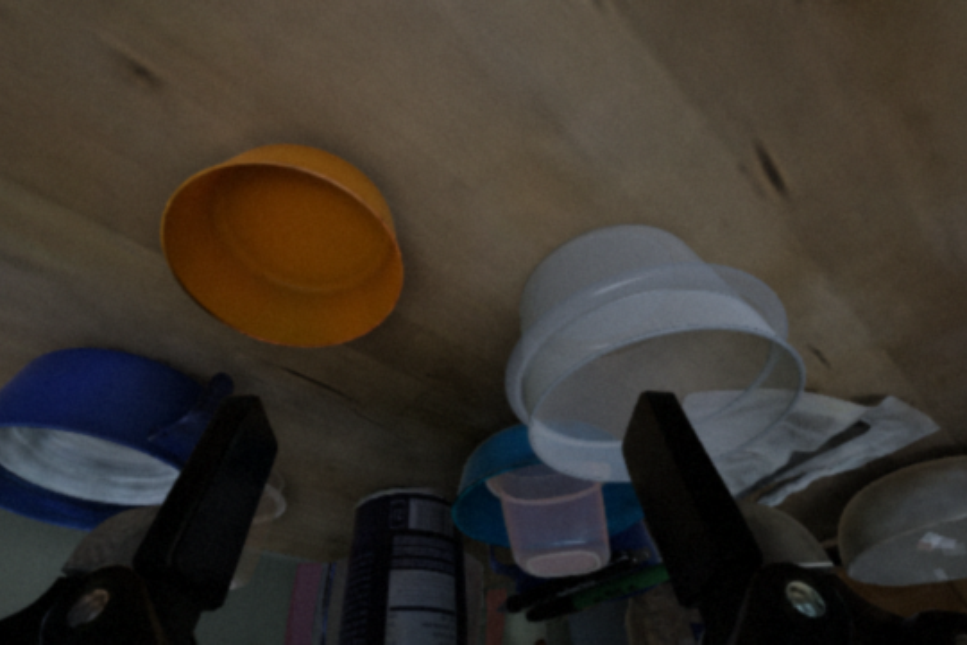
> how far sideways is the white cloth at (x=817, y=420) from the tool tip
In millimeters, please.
Right by 207 millimeters
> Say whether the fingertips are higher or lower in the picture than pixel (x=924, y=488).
Higher
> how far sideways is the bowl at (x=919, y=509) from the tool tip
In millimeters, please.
Right by 280 millimeters
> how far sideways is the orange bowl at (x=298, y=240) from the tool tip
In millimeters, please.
Left by 59 millimeters
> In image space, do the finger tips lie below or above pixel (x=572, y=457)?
Above
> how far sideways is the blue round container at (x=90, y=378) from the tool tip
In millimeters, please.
Left by 156 millimeters
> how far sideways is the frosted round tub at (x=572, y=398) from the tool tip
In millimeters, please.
Right by 55 millimeters
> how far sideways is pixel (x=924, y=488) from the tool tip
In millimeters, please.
Right by 289 millimeters
